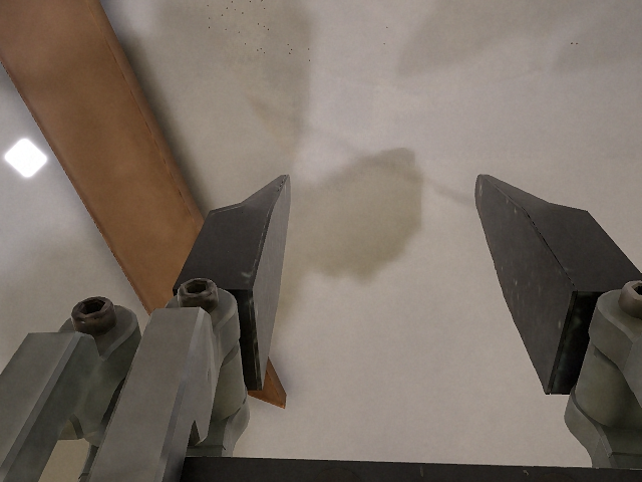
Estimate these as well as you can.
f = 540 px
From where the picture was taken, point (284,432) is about 25.1 cm away.
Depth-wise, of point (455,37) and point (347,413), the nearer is point (455,37).
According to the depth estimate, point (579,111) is 17.7 cm from the camera.
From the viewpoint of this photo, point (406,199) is 19.3 cm away.
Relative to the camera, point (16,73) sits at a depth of 16.5 cm.
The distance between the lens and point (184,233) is 19.1 cm.
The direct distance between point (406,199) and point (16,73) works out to 13.2 cm.
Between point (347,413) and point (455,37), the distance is 16.4 cm.
